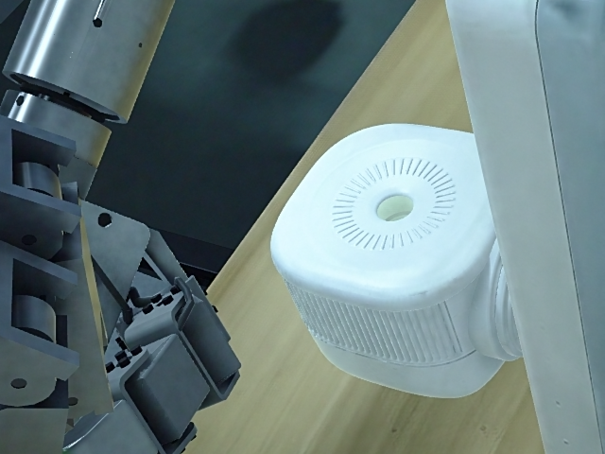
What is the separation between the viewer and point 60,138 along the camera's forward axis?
25.3 centimetres

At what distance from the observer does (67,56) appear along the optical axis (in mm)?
431

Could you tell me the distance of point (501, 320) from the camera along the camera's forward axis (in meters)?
0.273

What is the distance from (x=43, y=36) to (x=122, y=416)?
15.0 cm

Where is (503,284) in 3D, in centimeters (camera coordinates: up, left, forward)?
(-1.3, -4.6, 27.0)

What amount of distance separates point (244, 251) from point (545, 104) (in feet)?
1.561

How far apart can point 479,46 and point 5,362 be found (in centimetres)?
10.3

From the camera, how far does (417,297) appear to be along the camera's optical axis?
267 millimetres

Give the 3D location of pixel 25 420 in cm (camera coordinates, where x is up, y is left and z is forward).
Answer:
(-3.7, 5.4, 23.1)

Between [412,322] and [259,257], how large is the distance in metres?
0.379

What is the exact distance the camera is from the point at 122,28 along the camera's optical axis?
0.437 m

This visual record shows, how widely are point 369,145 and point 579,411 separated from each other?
0.298 feet

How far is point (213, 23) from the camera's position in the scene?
76.22 inches

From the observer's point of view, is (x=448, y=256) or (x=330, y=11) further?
(x=330, y=11)

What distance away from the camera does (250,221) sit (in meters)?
1.627

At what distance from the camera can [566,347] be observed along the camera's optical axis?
0.765 feet

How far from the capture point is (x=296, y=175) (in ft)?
2.240

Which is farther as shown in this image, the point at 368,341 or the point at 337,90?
the point at 337,90

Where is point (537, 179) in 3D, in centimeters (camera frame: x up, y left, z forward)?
(0.8, -4.0, 20.1)

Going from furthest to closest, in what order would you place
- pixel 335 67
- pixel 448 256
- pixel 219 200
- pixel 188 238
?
pixel 335 67 > pixel 219 200 > pixel 188 238 > pixel 448 256

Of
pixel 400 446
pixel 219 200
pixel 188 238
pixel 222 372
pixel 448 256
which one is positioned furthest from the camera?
pixel 219 200

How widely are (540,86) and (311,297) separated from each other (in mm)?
114
